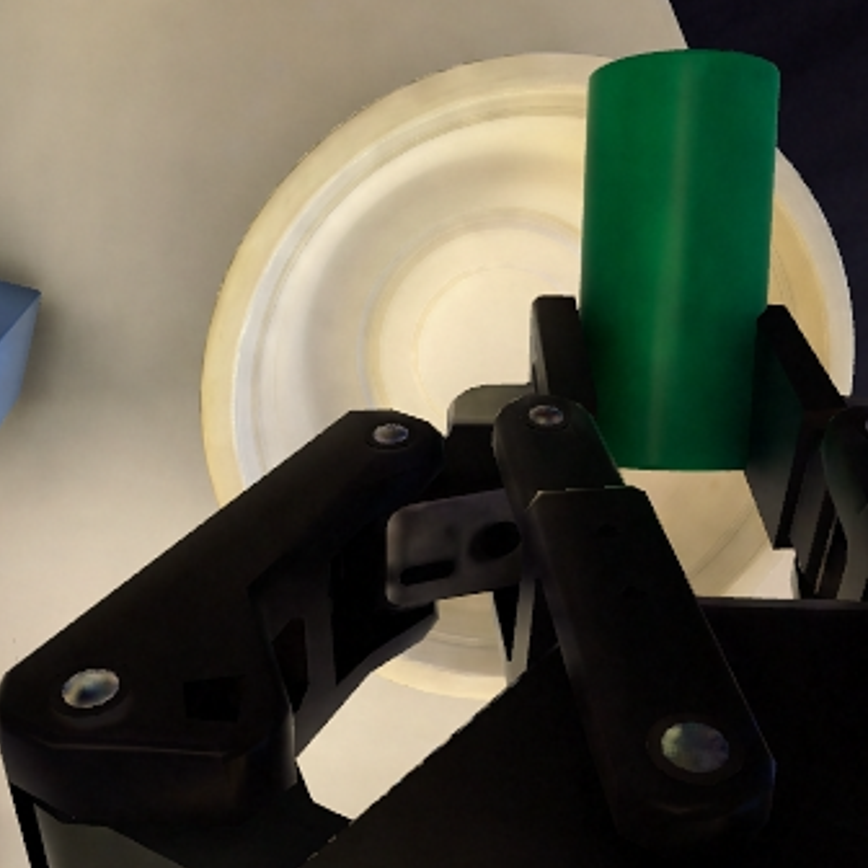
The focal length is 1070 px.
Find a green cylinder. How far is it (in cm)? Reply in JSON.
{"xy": [665, 145], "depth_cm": 15.3}
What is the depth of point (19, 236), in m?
0.270
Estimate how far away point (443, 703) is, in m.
0.341
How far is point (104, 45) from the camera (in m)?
0.259
